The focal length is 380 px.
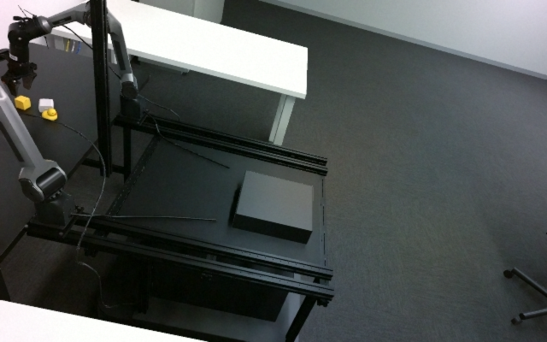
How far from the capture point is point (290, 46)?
2.52 m

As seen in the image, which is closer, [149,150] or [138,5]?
[149,150]

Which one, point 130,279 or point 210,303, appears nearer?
point 210,303

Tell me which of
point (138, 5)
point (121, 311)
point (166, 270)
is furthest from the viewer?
point (138, 5)

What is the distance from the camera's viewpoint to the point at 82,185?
216.6cm

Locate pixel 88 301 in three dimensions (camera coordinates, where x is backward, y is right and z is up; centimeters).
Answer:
(-166.5, -81.2, -57.2)

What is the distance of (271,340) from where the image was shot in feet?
4.79

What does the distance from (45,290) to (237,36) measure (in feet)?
5.79

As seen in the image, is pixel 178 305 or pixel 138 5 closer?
pixel 178 305

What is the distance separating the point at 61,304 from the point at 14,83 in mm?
931

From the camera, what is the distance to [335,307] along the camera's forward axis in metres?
1.94

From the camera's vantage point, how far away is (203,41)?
7.379 ft

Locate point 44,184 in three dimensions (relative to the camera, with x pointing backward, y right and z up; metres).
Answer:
(-0.983, -0.592, -0.034)

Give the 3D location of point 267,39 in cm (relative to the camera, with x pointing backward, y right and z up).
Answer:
(-251.9, -4.3, 87.1)

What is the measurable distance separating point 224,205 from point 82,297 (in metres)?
0.87

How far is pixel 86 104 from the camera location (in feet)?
5.03

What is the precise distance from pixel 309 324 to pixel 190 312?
0.64 m

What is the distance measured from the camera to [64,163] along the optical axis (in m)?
1.25

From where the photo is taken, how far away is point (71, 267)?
177.0 cm

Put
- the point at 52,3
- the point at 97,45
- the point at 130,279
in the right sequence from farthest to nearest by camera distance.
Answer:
the point at 52,3 > the point at 130,279 > the point at 97,45

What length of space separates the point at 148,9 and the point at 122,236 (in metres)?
1.45

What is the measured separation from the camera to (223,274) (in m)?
1.11

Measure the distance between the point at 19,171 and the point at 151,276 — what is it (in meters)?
0.64
